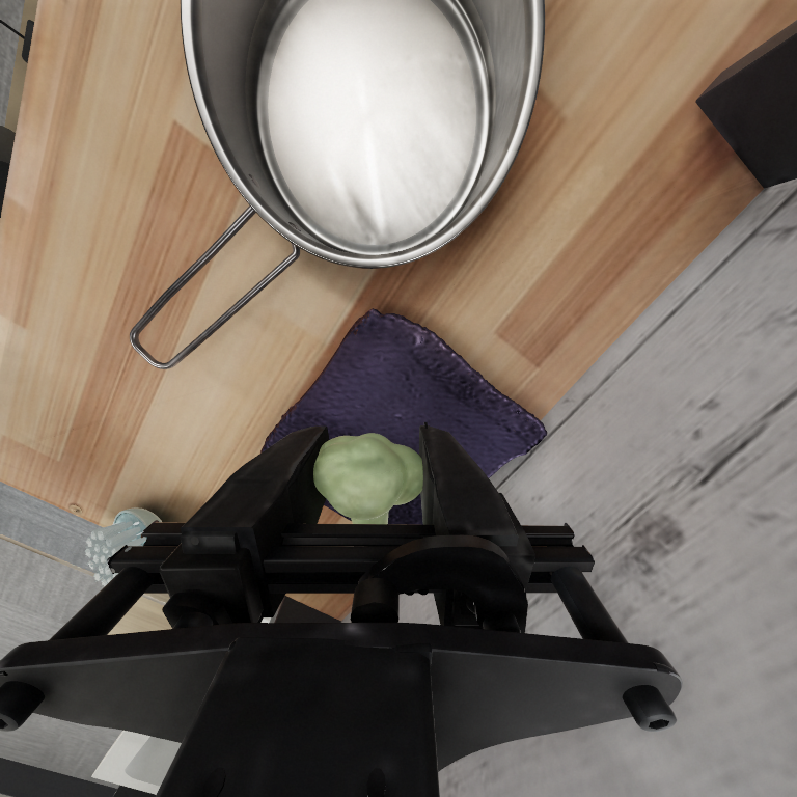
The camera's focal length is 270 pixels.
Is the silver saucepan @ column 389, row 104 within a radius of 2 inches around the gripper fingertips? (yes/no)
no
